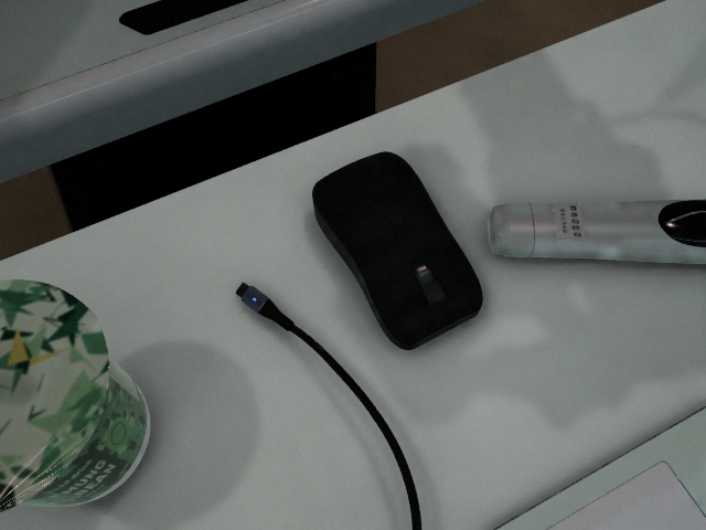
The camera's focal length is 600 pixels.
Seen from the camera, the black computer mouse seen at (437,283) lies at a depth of 33 centimetres.
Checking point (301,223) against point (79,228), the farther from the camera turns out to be point (79,228).
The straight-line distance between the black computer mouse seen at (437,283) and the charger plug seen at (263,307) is 10 centimetres.
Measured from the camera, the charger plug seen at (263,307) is 35 centimetres away.
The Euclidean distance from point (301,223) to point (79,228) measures 65 centimetres.
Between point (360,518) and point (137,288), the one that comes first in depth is point (360,518).
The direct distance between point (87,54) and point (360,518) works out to 38 centimetres.
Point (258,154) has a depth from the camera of 96 centimetres.
